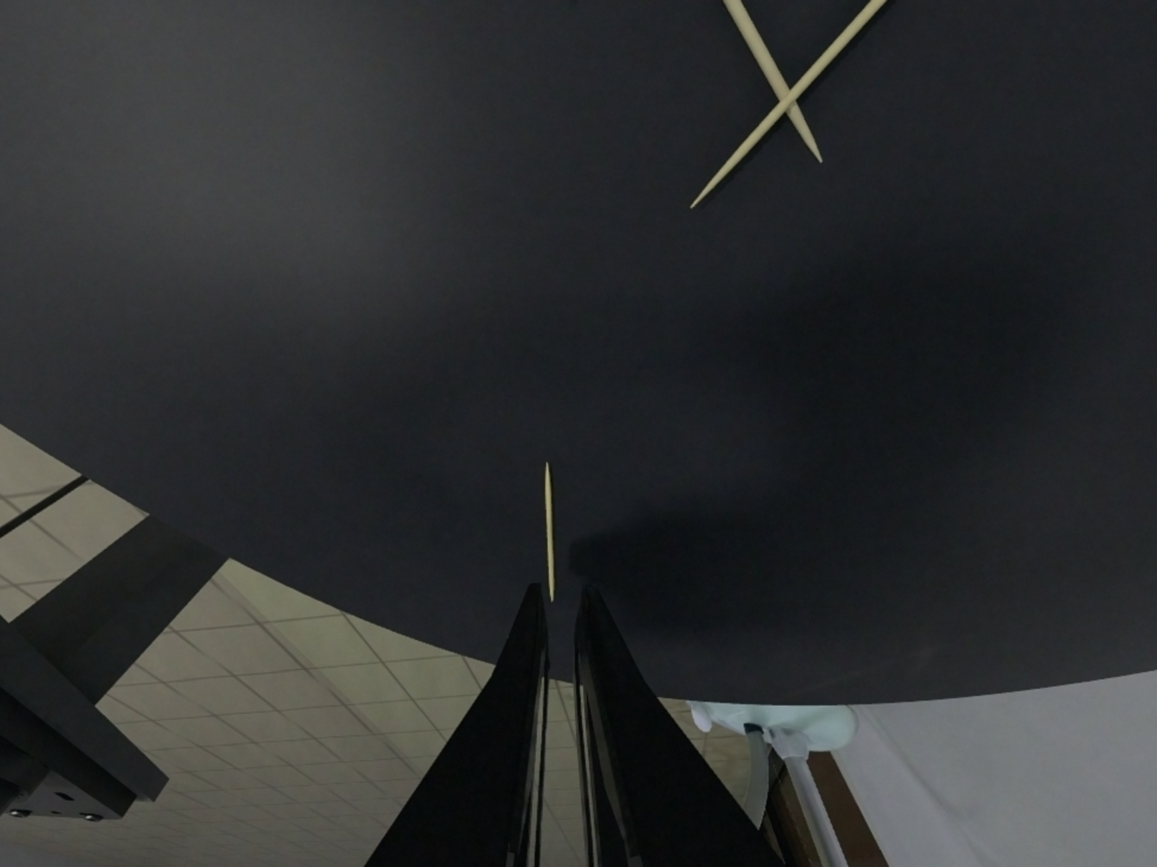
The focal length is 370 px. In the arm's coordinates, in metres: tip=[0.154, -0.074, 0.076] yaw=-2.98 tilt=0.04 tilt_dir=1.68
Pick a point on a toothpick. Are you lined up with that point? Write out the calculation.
Toothpick: pixel (743, 18)
Where the gripper would land: (557, 546)
Offset right in the image ~ 0.026 m
Offset up in the image ~ 0.115 m
Image right, in the arm's axes = (cos(yaw), sin(yaw)) = (cos(-2.98), sin(-2.98)) = (-0.987, -0.161)
Image up, in the arm's axes = (-sin(yaw), cos(yaw)) = (0.161, -0.987)
Move = offset right * image right + offset up * image up = 0.026 * (-0.987, -0.161) + 0.115 * (0.161, -0.987) = (-0.007, -0.118) m
Target = tip + move = (0.154, -0.074) + (-0.007, -0.118) = (0.147, -0.192) m
Distance to move = sqrt((-0.007)**2 + (-0.118)**2) = 0.118 m
Lined up (within 0.02 m)? 0.118 >= 0.02, so no
